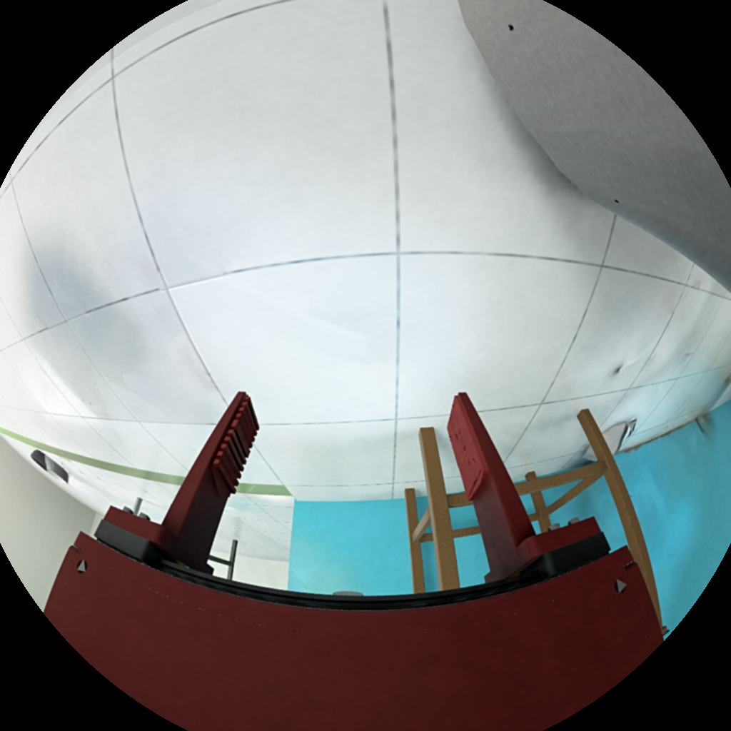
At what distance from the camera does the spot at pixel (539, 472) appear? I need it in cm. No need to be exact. 100
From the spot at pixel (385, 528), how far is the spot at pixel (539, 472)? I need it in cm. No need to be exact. 70
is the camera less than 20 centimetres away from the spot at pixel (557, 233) no
